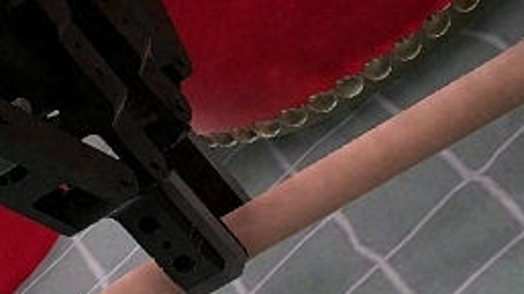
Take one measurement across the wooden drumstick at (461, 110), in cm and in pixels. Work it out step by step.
Actual span ≈ 1.5 cm
Endpoints: (446, 85), (474, 132)
Span in pixels = √((474 − 446)² + (132 − 85)²) = 55 px
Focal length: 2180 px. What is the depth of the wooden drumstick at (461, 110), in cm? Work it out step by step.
Distance = focal length × actual span / span in pixels = 2180 × 1.5 / 55 = 59.5 cm
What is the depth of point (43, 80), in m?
0.59
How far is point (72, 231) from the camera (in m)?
0.61
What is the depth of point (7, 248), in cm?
85.6
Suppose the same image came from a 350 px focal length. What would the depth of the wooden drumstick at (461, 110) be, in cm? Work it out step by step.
Distance = focal length × actual span / span in pixels = 350 × 1.5 / 55 = 9.5 cm
